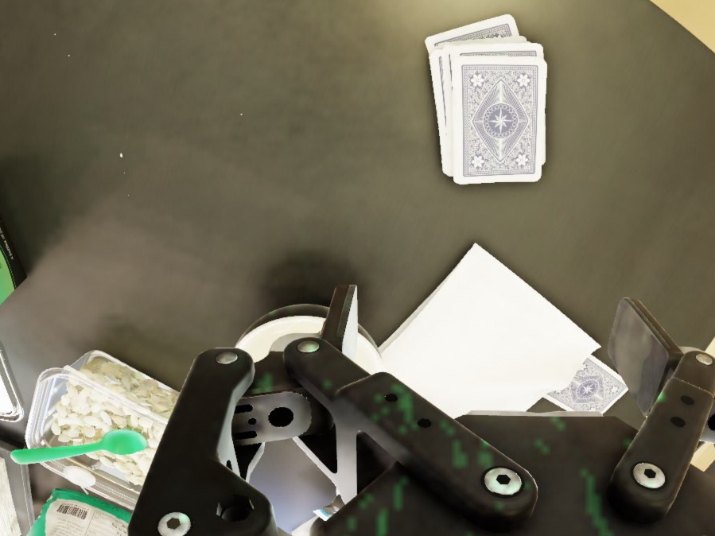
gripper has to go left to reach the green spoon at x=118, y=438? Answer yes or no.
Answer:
Yes.
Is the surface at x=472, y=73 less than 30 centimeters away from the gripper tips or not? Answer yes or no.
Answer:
Yes.
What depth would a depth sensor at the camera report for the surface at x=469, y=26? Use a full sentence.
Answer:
The surface at x=469, y=26 lies at roughly 28.7 centimeters from the camera.
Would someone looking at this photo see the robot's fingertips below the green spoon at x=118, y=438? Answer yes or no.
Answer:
No.
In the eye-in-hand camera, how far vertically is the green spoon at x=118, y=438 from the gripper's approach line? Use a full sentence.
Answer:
In the gripper's frame, the green spoon at x=118, y=438 sits relative to its pointing line, up or down, at 21.2 centimeters down.
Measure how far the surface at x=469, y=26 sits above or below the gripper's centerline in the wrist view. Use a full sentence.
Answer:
The up/down offset of the surface at x=469, y=26 from the tool axis, in the tool frame, is 10.9 centimeters up.
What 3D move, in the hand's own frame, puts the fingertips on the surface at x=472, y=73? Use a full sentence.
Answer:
Move the gripper 1.4 centimeters right, 7.7 centimeters up and 18.2 centimeters forward.
